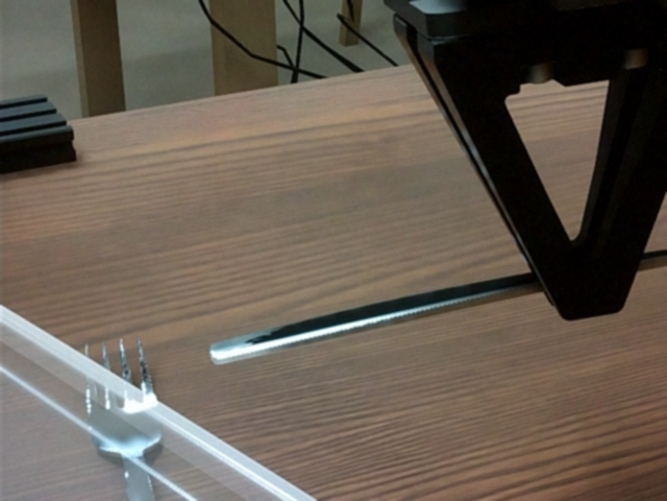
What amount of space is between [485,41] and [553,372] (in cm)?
27.1

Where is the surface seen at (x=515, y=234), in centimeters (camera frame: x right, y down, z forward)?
(4.3, -0.4, 35.7)

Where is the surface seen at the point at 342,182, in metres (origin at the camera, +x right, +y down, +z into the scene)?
(0.004, -0.034, 0.735)

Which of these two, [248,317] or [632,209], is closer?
[632,209]

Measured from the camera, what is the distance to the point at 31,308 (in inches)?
24.46

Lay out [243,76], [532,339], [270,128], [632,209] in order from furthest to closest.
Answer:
1. [243,76]
2. [270,128]
3. [532,339]
4. [632,209]

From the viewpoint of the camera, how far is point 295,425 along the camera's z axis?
0.534 m

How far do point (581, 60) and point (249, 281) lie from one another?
338 millimetres

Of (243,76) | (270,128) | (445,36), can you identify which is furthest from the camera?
(243,76)

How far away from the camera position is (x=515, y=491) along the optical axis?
0.493m

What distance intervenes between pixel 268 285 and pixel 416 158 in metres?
0.157

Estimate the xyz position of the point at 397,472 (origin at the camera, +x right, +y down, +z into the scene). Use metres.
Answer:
(0.022, 0.075, 0.505)

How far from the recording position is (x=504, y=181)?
13.12 inches

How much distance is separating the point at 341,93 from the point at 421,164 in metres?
0.117

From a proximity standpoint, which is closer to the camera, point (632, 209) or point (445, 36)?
point (445, 36)

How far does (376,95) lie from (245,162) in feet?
0.390

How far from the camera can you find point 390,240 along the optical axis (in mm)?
672

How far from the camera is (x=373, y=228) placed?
68.5cm

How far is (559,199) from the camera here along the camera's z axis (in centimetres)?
70.8

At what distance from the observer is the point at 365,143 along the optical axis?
781 millimetres

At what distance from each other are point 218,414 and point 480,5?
264mm

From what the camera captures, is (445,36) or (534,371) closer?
(445,36)

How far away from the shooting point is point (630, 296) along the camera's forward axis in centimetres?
61.6
